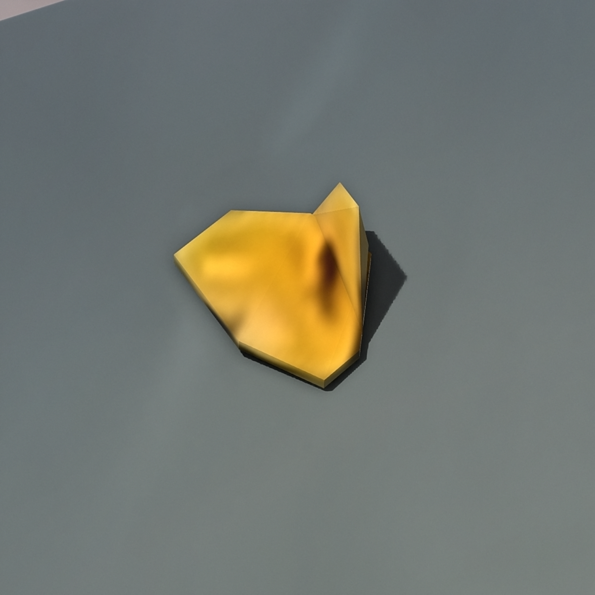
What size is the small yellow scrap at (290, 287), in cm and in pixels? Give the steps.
Physical size: about 4.2 cm
Opposite edges: (228, 335), (365, 232)
Apparent size = sqrt((365 - 228)^2 + (335 - 232)^2) = 171 px
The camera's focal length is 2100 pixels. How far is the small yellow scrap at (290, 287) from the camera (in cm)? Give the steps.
Distance from the camera = focal length * physical size / apparent size = 2100 * 4.2 / 171 = 51.6 cm
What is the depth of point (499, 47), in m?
0.597
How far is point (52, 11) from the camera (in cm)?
60.3
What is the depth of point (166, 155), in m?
0.566
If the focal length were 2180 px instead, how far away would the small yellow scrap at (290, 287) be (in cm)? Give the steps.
Distance from the camera = focal length * physical size / apparent size = 2180 * 4.2 / 171 = 53.5 cm
